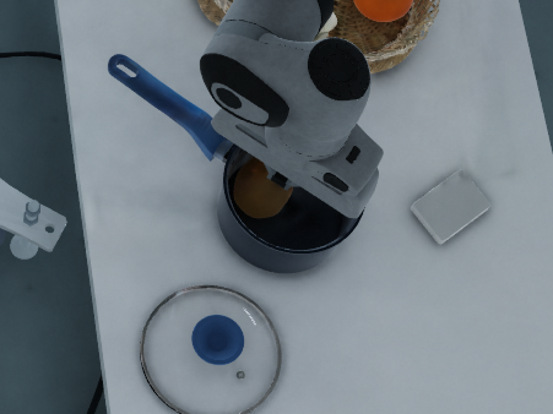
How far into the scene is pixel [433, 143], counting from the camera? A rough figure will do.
about 247 centimetres

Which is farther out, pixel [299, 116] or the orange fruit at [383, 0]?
the orange fruit at [383, 0]

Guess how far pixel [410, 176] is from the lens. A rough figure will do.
about 245 centimetres

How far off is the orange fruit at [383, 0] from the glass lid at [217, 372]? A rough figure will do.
about 52 centimetres

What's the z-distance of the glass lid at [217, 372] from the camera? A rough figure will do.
about 227 centimetres

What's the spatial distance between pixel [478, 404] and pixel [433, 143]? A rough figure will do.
about 34 centimetres

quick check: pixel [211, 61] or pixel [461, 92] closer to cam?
pixel [211, 61]

